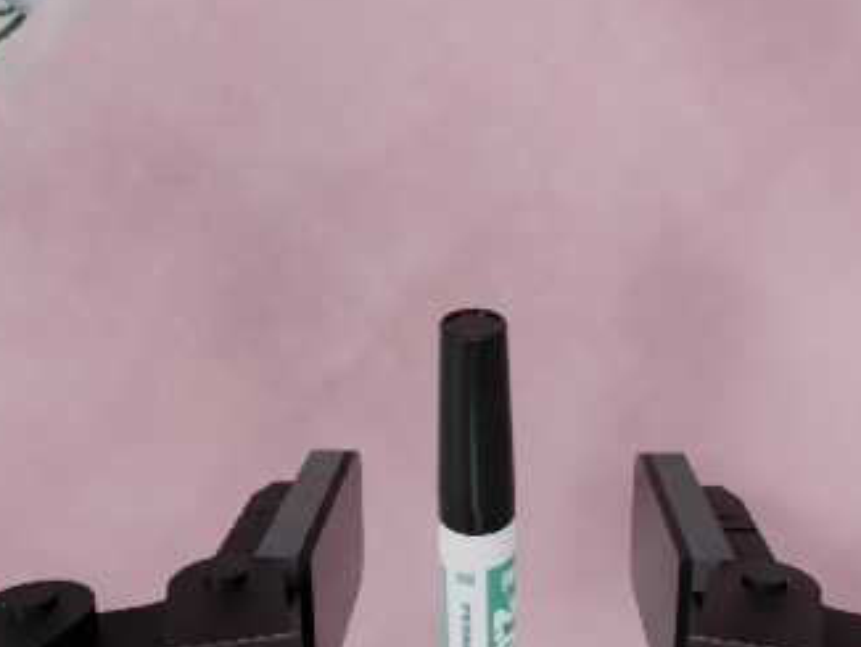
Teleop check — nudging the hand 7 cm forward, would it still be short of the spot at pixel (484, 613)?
no
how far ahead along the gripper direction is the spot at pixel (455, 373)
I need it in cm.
Looks like 4.2 cm.
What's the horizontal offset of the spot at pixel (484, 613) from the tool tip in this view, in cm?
Best guess: 0.3 cm to the left.
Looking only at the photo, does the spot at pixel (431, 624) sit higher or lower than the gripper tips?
In the photo, the spot at pixel (431, 624) appears lower than the gripper tips.
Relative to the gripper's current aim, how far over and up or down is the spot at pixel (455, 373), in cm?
Move 0.8 cm to the left and 1.0 cm up to align with the spot at pixel (455, 373).
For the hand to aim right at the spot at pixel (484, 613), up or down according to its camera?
It's down.
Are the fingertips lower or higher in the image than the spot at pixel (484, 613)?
In the image, the fingertips appear higher than the spot at pixel (484, 613).
